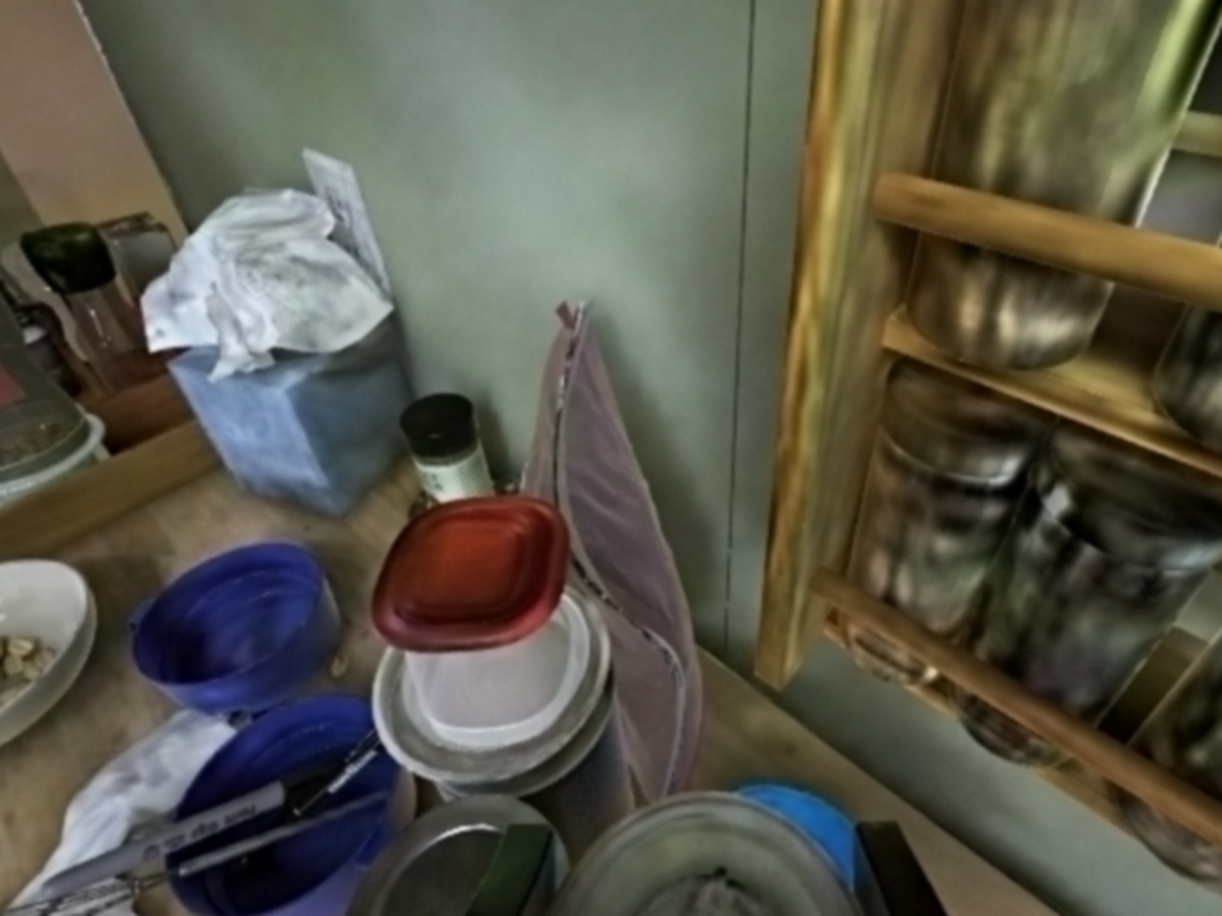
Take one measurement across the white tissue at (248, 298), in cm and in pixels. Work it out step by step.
Real size ≈ 14.2 cm
Opposite edges: (175, 347), (333, 243)
Apparent size = √((333 - 175)² + (347 - 243)²) = 189 px
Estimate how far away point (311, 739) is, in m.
0.395
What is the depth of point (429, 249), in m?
0.465
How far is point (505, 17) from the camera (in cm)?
31.0
